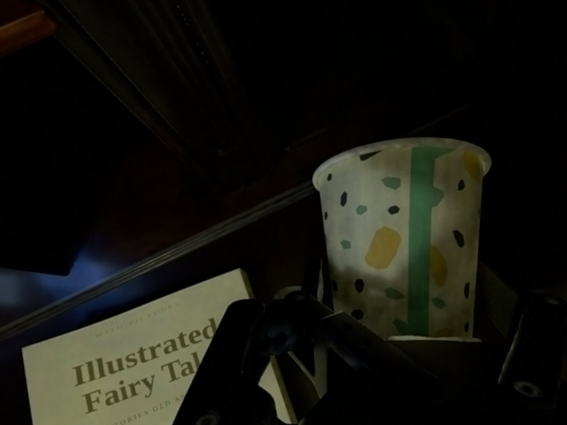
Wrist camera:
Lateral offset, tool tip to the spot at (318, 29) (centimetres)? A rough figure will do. 5 cm to the left.
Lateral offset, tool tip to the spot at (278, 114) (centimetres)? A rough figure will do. 8 cm to the left.
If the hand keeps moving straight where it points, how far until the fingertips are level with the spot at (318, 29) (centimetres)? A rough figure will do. 11 cm.
